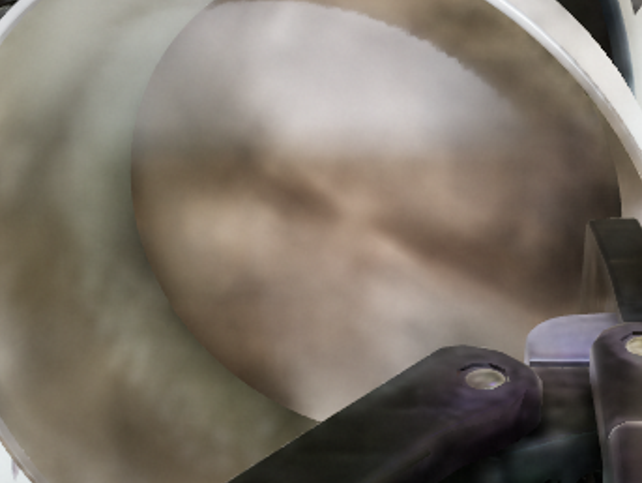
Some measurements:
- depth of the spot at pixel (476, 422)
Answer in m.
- Its depth is about 0.115 m.
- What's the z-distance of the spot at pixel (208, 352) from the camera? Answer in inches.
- It's 8.6 in away.
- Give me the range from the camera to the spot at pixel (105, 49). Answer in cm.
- Somewhere near 19.1 cm.
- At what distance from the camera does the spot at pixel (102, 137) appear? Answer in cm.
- Roughly 20.3 cm from the viewpoint.
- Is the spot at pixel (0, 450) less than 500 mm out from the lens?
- No
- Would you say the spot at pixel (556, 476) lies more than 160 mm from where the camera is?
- No
